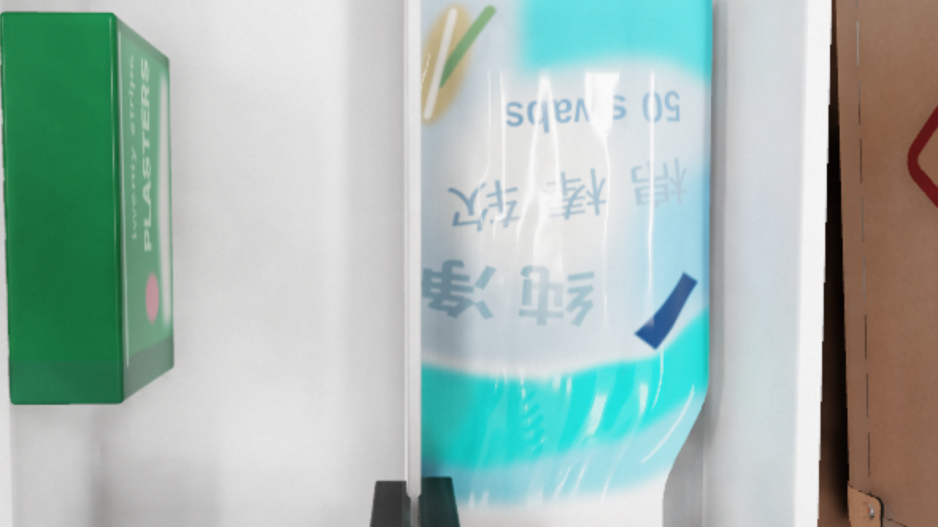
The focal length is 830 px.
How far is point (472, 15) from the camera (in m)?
0.16
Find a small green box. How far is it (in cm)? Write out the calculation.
Location: (65, 327)
Endpoints: (83, 13), (92, 404)
Span in pixels = √((92 - 83)² + (404 - 13)²) = 391 px
Real span ≈ 6.4 cm
Distance from the camera = focal length × real span / span in pixels = 830 × 6.4 / 391 = 13.6 cm
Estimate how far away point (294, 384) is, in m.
0.17
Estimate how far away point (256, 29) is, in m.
0.17
